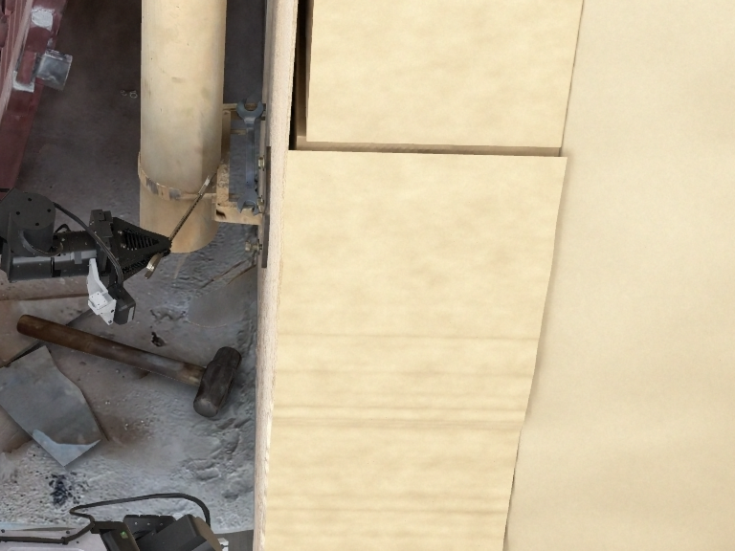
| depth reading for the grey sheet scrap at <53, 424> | 13.6 feet |
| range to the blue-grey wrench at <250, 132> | 13.2 feet |
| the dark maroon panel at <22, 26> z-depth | 13.4 feet |
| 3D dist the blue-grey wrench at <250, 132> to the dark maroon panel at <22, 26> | 1.1 feet |
